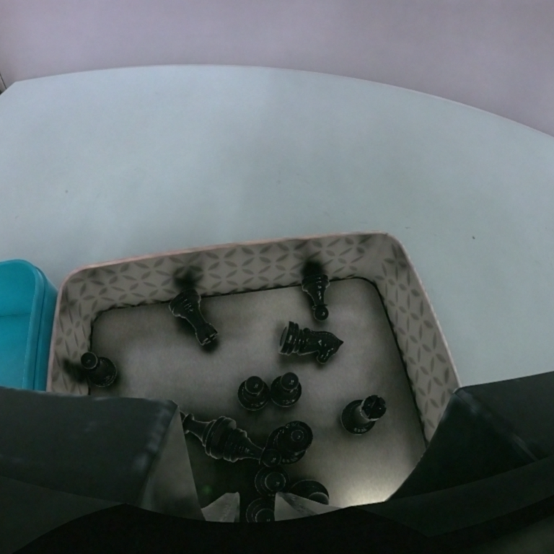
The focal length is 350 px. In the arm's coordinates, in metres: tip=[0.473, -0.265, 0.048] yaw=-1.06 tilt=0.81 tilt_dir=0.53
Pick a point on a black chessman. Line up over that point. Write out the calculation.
Black chessman: pixel (298, 440)
Where the gripper would land: (254, 488)
Gap right in the image ≈ 0.015 m
Gap up in the image ≈ 0.019 m
Image right, in the arm's axes = (cos(yaw), sin(yaw)) = (cos(-1.06), sin(-1.06)) = (0.489, -0.872)
Image up, in the arm's axes = (-sin(yaw), cos(yaw)) = (0.872, 0.489)
Move = gap right · image right + gap up · image up = 0.015 · (0.489, -0.872) + 0.019 · (0.872, 0.489) = (0.024, -0.004) m
Goal = tip + move = (0.473, -0.265) + (0.024, -0.004) = (0.497, -0.269) m
Distance to move = √(0.024² + (-0.004)²) = 0.024 m
Lined up already (within 0.02 m)? 0.024 ≥ 0.02, so no
